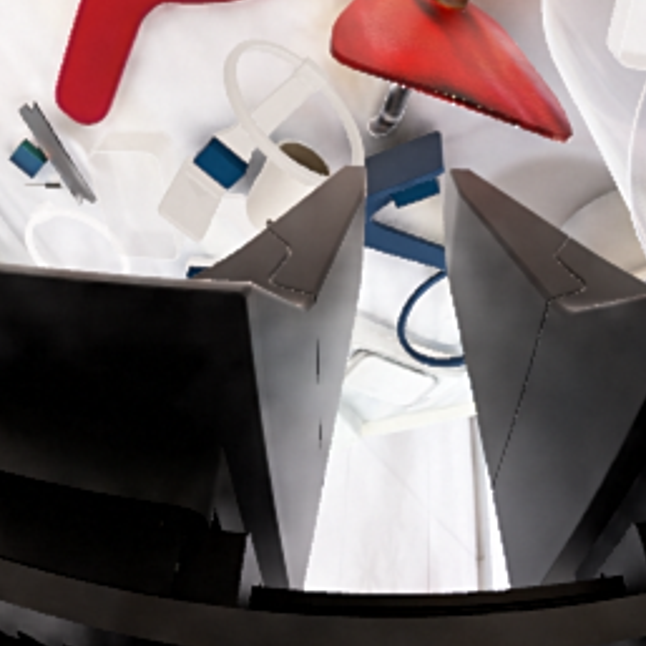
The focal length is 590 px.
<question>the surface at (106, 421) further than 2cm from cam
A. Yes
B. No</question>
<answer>A</answer>
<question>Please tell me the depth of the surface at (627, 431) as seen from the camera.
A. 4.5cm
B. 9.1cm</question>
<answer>A</answer>
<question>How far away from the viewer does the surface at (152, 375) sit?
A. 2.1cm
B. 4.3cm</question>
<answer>B</answer>
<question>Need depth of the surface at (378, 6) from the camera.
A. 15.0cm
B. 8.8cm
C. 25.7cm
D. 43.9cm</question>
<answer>A</answer>
